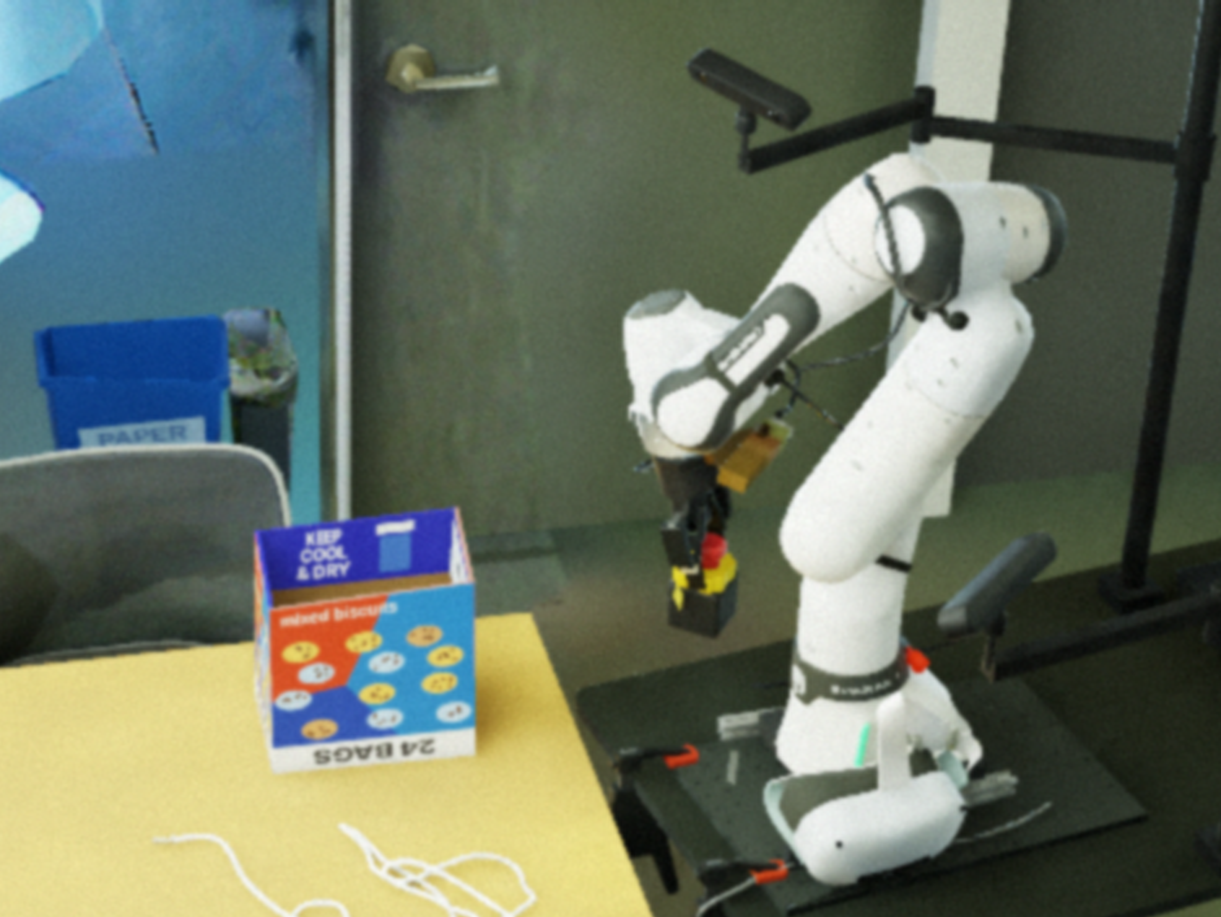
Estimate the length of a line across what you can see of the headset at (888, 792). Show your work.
Actual size ~ 23.7 cm
Opposite edges: (797, 858), (969, 735)
Size in the image = sqrt((969 - 797)**2 + (858 - 735)**2) = 211 px
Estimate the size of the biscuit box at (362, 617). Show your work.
Actual size ~ 28.0 cm
Opposite edges: (353, 520), (376, 763)
Size in the image = sqrt((376 - 353)**2 + (763 - 520)**2) = 244 px
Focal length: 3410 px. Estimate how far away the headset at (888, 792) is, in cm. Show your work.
Depth = focal length * actual size / size in the image = 3410 * 23.7 / 211 = 383.0 cm
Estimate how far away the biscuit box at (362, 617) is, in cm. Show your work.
Depth = focal length * actual size / size in the image = 3410 * 28.0 / 244 = 391.3 cm
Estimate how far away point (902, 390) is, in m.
3.49
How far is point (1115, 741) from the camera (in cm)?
393.2
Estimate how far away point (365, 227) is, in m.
5.68
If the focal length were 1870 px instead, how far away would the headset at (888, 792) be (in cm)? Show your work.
Depth = focal length * actual size / size in the image = 1870 * 23.7 / 211 = 210.0 cm
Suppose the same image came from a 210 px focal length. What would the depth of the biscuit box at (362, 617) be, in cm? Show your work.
Depth = focal length * actual size / size in the image = 210 * 28.0 / 244 = 24.1 cm
